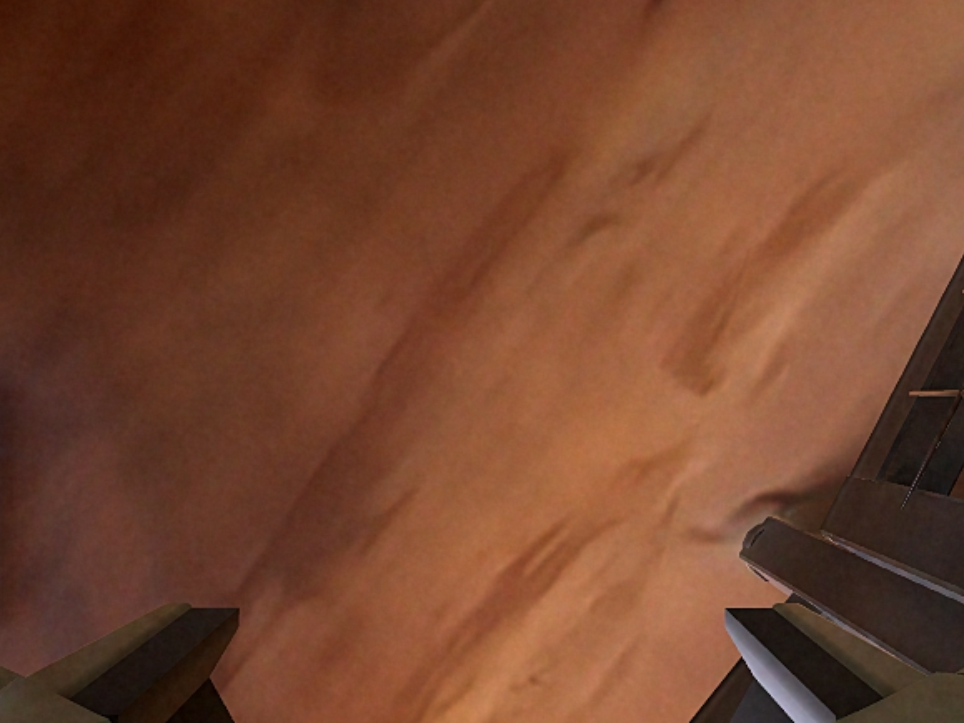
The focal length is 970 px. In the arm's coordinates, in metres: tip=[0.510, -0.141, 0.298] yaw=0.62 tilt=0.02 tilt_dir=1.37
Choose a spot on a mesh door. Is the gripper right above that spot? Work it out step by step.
Mesh door: pixel (914, 448)
Where the gripper would land: (481, 486)
Gap right in the picture: about 0.140 m
Gap up in the picture: about 0.026 m
Picture right, in the arm's axes = (cos(yaw), sin(yaw)) = (cos(0.62), sin(0.62)) = (0.814, 0.581)
Picture up, in the arm's axes = (-sin(yaw), cos(yaw)) = (-0.581, 0.814)
Move = gap right * picture right + gap up * picture up = 0.140 * (0.814, 0.581) + 0.026 * (-0.581, 0.814) = (0.099, 0.103) m
Goal = tip + move = (0.510, -0.141) + (0.099, 0.103) = (0.609, -0.038) m
Distance to move = sqrt(0.099^2 + 0.103^2) = 0.143 m
Lined up (within 0.02 m)? 0.143 >= 0.02, so no
